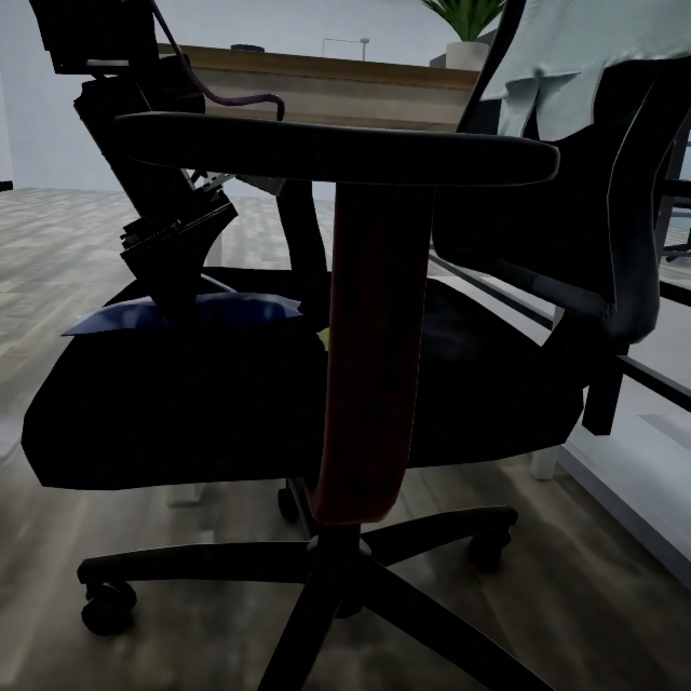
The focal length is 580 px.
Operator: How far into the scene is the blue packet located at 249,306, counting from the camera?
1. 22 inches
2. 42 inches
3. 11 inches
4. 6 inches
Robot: 1
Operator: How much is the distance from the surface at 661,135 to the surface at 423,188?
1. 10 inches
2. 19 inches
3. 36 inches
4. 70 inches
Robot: 1
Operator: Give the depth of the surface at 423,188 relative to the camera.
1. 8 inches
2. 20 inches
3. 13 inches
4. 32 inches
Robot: 3
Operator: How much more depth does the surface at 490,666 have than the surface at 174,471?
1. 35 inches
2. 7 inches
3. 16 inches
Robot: 2
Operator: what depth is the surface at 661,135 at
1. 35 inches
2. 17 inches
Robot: 2
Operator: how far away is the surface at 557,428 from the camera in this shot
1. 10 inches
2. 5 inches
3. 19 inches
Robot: 3
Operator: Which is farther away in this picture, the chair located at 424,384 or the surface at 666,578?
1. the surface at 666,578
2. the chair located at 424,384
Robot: 1
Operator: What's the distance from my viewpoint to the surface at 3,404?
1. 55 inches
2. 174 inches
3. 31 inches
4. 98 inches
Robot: 1
